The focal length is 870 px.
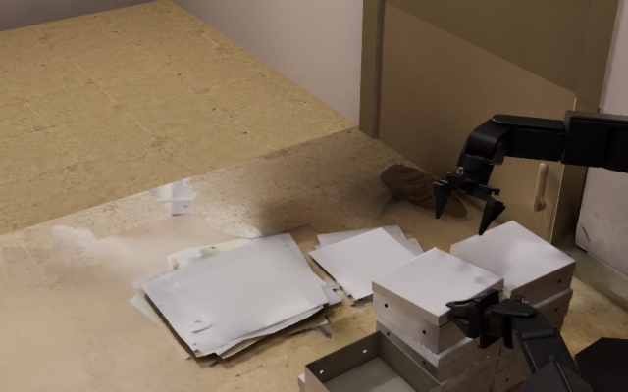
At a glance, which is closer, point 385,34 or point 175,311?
point 175,311

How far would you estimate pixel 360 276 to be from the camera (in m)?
2.352

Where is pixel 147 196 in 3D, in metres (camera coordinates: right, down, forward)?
(-0.523, 0.002, 2.732)

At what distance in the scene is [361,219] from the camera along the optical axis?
8.608 feet

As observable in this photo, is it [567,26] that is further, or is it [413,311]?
[567,26]

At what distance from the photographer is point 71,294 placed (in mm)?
2309

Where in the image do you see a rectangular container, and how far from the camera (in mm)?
[436, 359], 1770 mm

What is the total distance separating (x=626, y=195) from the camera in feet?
7.030

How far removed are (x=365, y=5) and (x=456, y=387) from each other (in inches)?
57.40

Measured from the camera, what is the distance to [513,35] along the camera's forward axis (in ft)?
7.670

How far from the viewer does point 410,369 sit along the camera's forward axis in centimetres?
178.2

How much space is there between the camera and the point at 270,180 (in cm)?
281.6

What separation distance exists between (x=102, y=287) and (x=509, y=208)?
1.182m

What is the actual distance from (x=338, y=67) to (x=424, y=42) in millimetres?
543

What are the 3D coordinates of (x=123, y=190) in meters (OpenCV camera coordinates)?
(-0.606, -0.017, 2.763)

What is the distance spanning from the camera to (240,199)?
8.918 feet

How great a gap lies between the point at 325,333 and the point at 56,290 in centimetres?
73.7

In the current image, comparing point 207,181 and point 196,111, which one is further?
point 196,111
